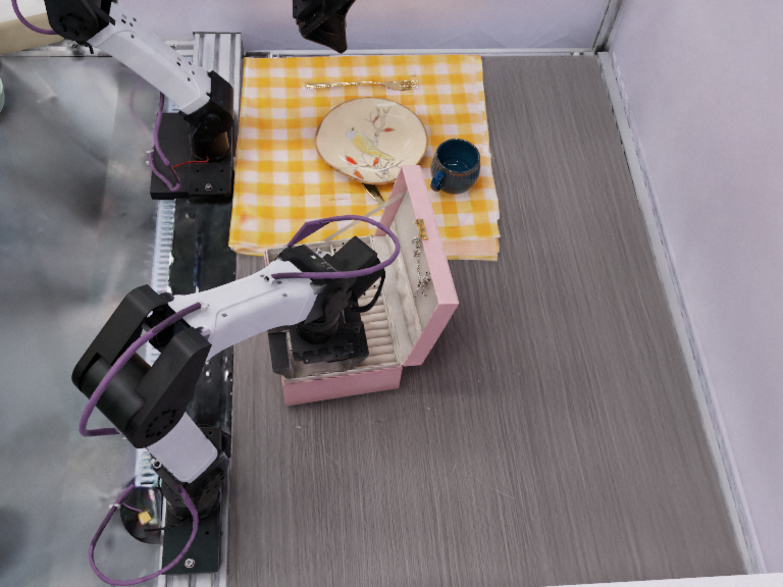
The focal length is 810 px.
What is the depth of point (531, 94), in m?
1.545
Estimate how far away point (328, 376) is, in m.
1.135
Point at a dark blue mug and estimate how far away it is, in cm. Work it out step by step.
Pixel: (460, 165)
Endpoints: (455, 138), (455, 194)
Apparent size = 194 - 138 = 56 px
Physical size ≈ 9.7 cm
Distance = focal length · physical size / apparent size = 810 · 9.7 / 56 = 140.3 cm
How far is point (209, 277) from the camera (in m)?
1.295
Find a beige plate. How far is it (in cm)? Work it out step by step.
Pixel: (341, 140)
Endpoints: (325, 115), (419, 163)
Apparent size = √((419 - 325)² + (163 - 115)²) = 106 px
Physical size ≈ 19.6 cm
Distance = focal length · physical size / apparent size = 810 · 19.6 / 106 = 149.8 cm
